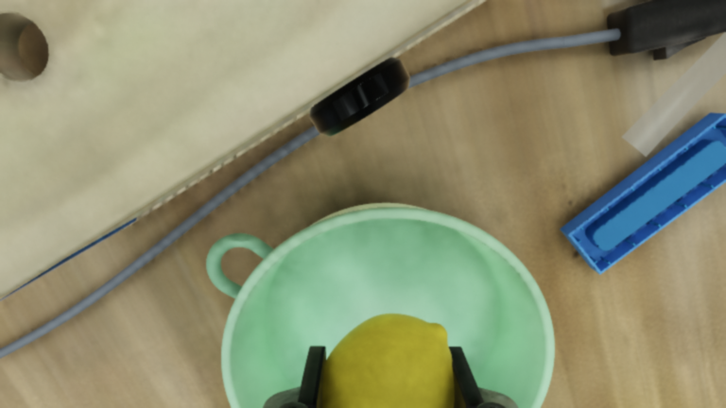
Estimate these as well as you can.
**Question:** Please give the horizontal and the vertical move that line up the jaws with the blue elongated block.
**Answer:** About 5.9 inches right and 2.8 inches up.

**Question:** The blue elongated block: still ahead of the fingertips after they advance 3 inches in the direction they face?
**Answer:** no

